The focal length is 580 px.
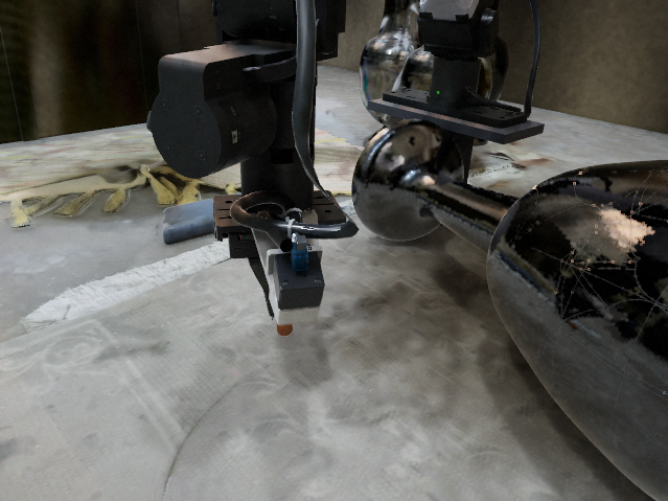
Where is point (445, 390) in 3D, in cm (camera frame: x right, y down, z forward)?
(9.6, 12.0, 49.4)

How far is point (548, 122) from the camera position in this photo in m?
1.469

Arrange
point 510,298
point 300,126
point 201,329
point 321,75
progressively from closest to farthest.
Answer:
1. point 300,126
2. point 510,298
3. point 201,329
4. point 321,75

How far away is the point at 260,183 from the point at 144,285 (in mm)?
276

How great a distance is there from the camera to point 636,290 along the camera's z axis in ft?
1.068

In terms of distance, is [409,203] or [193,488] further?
[409,203]

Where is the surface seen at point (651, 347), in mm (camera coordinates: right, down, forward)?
(171, 52, 309)

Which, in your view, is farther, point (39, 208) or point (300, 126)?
point (39, 208)

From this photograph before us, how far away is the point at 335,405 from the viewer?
47.2 cm

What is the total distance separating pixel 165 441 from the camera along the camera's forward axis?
42.9 cm

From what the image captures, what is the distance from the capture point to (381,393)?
0.487 m

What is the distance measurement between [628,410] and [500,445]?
0.443ft

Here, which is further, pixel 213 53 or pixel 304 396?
pixel 304 396

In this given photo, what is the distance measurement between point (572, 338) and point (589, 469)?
0.125 meters

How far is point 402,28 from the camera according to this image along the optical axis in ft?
3.475

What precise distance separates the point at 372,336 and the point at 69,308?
310mm

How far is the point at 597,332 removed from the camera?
1.128 ft

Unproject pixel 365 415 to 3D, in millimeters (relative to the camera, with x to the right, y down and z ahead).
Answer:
(25, 133, 463)

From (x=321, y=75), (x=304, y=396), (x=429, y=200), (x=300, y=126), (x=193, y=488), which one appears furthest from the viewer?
(x=321, y=75)

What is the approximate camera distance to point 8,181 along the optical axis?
36.21 inches

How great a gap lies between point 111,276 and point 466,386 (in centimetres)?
40.9

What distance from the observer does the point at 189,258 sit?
69.9 cm

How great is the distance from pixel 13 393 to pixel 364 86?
83.8 cm
